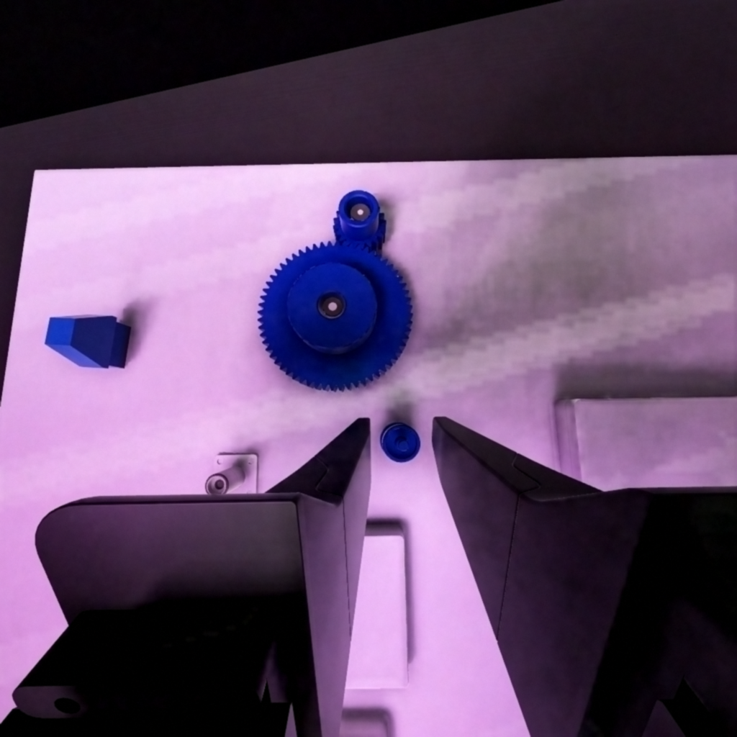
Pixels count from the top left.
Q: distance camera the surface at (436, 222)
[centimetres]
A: 14.0
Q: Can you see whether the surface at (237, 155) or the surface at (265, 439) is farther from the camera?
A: surface at (237, 155)
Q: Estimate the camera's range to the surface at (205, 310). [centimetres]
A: 13.6
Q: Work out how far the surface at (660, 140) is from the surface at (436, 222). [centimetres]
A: 12.2
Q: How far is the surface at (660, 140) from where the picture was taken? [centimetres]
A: 15.2
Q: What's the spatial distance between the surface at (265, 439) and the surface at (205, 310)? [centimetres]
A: 6.2
